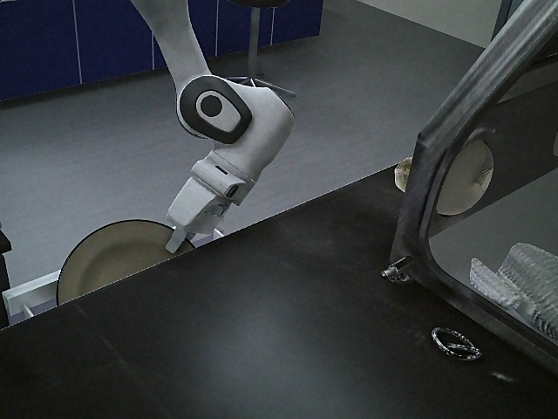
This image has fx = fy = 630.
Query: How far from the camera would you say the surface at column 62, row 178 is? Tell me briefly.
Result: The camera is 248.7 cm from the surface at column 62, row 178.
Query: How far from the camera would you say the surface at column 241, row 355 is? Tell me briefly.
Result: The camera is 78.1 cm from the surface at column 241, row 355.
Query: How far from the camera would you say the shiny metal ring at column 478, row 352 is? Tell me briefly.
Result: The camera is 79.9 cm from the shiny metal ring at column 478, row 352.
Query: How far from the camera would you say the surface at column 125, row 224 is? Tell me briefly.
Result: The camera is 100.2 cm from the surface at column 125, row 224.
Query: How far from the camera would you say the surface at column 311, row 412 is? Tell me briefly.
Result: The camera is 71.9 cm from the surface at column 311, row 412.
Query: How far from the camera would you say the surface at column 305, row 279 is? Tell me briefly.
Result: The camera is 91.3 cm from the surface at column 305, row 279.
